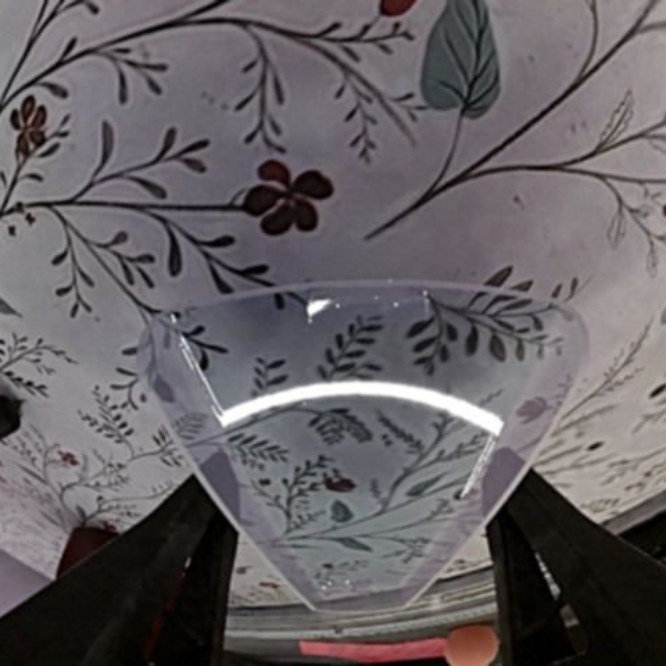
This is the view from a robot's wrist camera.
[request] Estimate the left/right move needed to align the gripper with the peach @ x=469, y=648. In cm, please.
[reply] 14.1 cm to the right
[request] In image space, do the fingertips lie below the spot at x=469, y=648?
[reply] no
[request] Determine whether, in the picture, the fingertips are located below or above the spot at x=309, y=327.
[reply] below
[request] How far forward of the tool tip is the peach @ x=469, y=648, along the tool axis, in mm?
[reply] 17 mm
